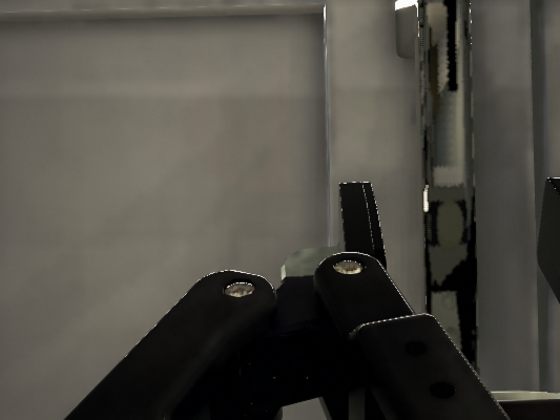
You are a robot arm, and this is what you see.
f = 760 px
Tell me which of the spot at [25, 146] and the spot at [417, 386] is more distant from the lens. the spot at [25, 146]
Distance of the spot at [20, 5] from the lens, in millimetres? approx. 211 mm
closer to camera: the spot at [161, 382] or the spot at [190, 110]? the spot at [161, 382]
distance camera the spot at [18, 49]
(in millimetres) approx. 218 mm
Distance of the spot at [25, 146] relative to the spot at [285, 15], in millimetres? approx. 83 mm
